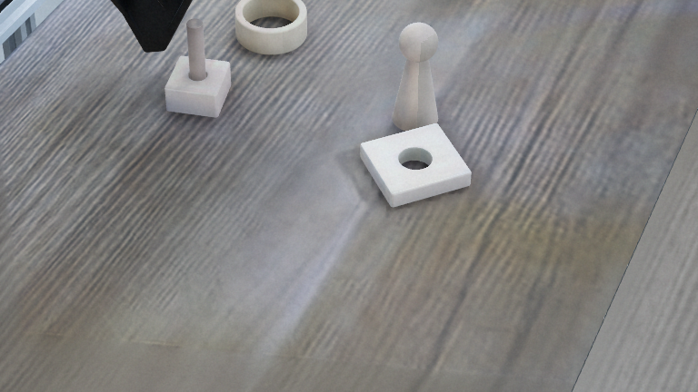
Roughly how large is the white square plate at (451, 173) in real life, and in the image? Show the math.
Physical size ≈ 4.6 cm
Edges: (372, 176), (457, 152)
Apparent size = √((457 - 372)² + (176 - 152)²) = 88 px
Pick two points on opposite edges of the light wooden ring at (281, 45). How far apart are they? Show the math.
Physical size ≈ 4.0 cm
Edges: (235, 27), (306, 27)
Apparent size = 306 - 235 = 71 px
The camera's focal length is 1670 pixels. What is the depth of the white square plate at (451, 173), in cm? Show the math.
Distance = focal length × physical size / apparent size = 1670 × 4.6 / 88 = 87.3 cm
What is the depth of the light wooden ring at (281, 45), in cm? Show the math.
Distance = focal length × physical size / apparent size = 1670 × 4.0 / 71 = 94.1 cm
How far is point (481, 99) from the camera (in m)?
0.902
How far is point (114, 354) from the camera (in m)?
0.762
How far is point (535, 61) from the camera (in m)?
0.928
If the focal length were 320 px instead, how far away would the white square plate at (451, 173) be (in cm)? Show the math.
Distance = focal length × physical size / apparent size = 320 × 4.6 / 88 = 16.7 cm
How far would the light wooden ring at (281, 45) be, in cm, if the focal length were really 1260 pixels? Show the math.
Distance = focal length × physical size / apparent size = 1260 × 4.0 / 71 = 71.0 cm
